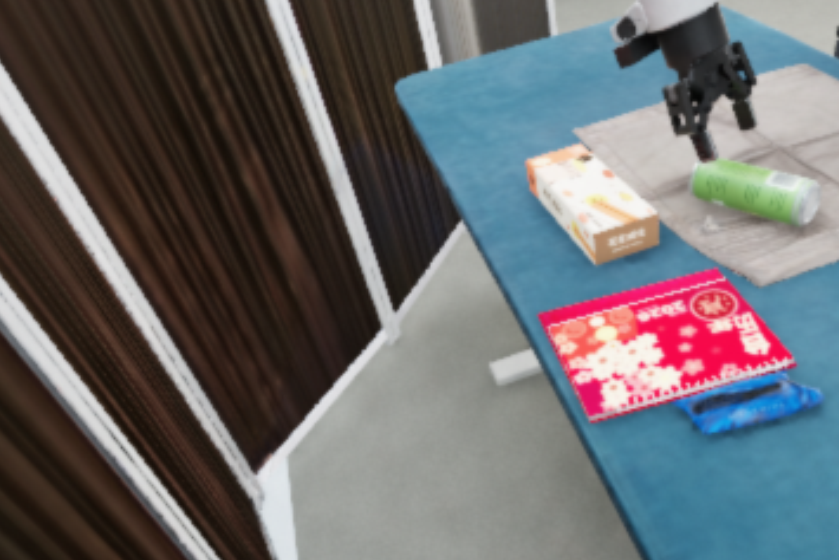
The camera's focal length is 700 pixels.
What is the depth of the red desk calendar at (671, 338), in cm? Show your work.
True size ~ 21.1 cm
Endpoints: (565, 368), (758, 315)
Size in the image = sqrt((758 - 565)**2 + (368 - 315)**2) = 200 px
Distance from the camera = focal length * true size / size in the image = 700 * 21.1 / 200 = 73.9 cm
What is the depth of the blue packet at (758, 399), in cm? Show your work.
True size ~ 11.0 cm
Endpoints: (690, 417), (805, 387)
Size in the image = sqrt((805 - 690)**2 + (417 - 387)**2) = 119 px
Distance from the camera = focal length * true size / size in the image = 700 * 11.0 / 119 = 64.7 cm
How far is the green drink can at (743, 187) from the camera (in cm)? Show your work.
True size ~ 15.4 cm
Endpoints: (690, 174), (817, 206)
Size in the image = sqrt((817 - 690)**2 + (206 - 174)**2) = 131 px
Distance from the camera = focal length * true size / size in the image = 700 * 15.4 / 131 = 82.3 cm
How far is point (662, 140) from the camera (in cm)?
106.4
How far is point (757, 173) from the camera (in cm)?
84.8
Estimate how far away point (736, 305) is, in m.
0.750
